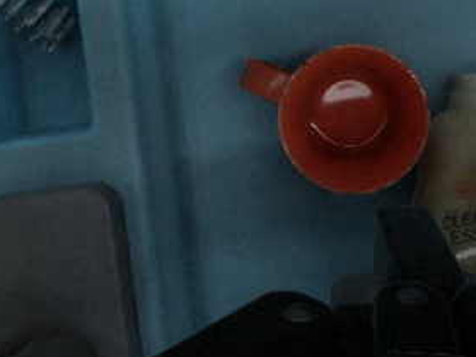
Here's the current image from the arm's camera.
grip width for the orange mug at (374,111) - 2 in
